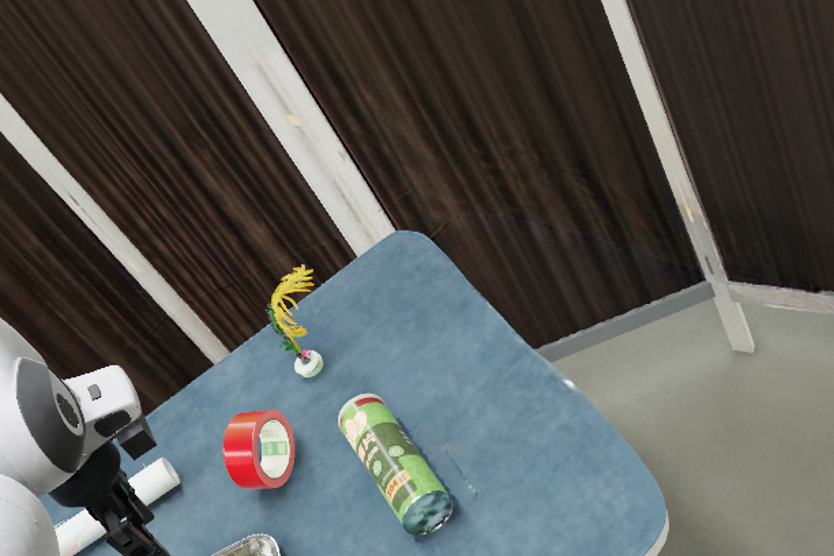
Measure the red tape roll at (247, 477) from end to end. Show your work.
Physical size ≈ 9.8 cm
Edge pixels: (258, 411), (258, 487)
Size in the image = 487 - 411 = 76 px
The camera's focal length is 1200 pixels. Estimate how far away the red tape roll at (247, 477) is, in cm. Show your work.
Depth = focal length · physical size / size in the image = 1200 · 9.8 / 76 = 154.7 cm
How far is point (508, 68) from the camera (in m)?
1.834
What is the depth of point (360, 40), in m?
1.770
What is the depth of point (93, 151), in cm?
197.6
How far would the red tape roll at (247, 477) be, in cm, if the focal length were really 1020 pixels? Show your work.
Depth = focal length · physical size / size in the image = 1020 · 9.8 / 76 = 131.5 cm
